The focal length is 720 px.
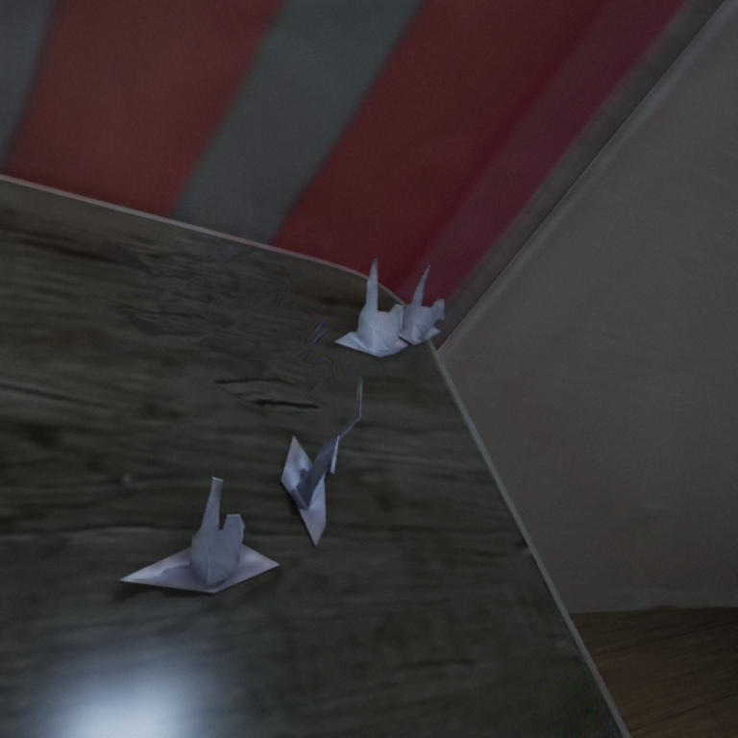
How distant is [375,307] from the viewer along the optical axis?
0.436 meters

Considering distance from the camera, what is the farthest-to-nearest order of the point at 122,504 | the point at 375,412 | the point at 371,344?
1. the point at 371,344
2. the point at 375,412
3. the point at 122,504

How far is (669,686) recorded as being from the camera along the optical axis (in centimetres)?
154.5

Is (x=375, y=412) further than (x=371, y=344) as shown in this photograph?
No

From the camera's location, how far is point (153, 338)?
354 mm

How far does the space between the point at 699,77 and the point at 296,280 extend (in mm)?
379

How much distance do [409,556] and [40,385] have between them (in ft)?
0.598

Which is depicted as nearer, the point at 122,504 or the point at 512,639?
the point at 122,504

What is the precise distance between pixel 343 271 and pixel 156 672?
31.4 cm

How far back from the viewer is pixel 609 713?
0.340 m

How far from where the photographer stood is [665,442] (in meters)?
1.054

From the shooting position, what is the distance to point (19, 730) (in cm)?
21.0

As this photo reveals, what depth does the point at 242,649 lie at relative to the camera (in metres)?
0.265

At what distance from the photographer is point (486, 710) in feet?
0.995

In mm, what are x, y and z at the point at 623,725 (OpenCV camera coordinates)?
(120, 168, 338)

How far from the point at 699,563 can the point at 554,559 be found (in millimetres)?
465

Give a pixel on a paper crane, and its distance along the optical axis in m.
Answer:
(218,553), 0.266 m

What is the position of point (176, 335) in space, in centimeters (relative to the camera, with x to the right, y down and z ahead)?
(-9.8, -1.7, 36.4)
